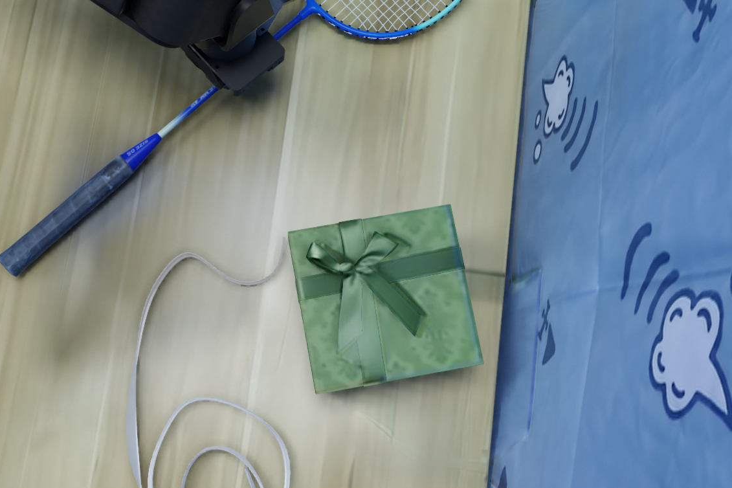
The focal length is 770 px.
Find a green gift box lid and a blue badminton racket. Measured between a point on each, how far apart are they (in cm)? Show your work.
Green gift box lid: at (376, 332), depth ≈ 70.3 cm
Blue badminton racket: at (30, 246), depth ≈ 77.1 cm
Offset in the image plane ≈ 34.9 cm
Depth offset = 77.1 − 70.3 = 6.8 cm
Straight-line distance = √(offset in the image plane² + depth offset²) = √(34.9² + 6.8²) = 35.6 cm
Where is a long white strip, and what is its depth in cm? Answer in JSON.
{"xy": [132, 420], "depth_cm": 77.3}
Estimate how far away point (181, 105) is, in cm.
83.4
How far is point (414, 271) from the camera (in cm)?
71.3
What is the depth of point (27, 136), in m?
0.824
